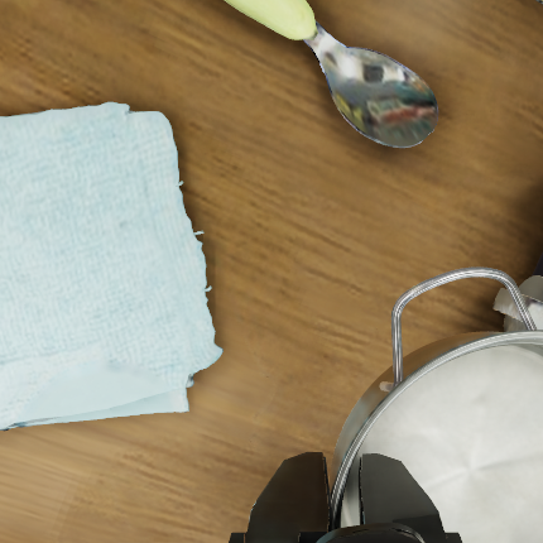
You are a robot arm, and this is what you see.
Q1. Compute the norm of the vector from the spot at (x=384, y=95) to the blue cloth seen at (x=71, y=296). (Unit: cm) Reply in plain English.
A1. Just about 13.5 cm.

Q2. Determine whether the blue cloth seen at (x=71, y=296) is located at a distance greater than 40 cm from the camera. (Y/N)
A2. N

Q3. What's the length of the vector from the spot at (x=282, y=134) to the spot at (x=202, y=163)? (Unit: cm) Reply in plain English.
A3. My estimate is 3.1 cm.

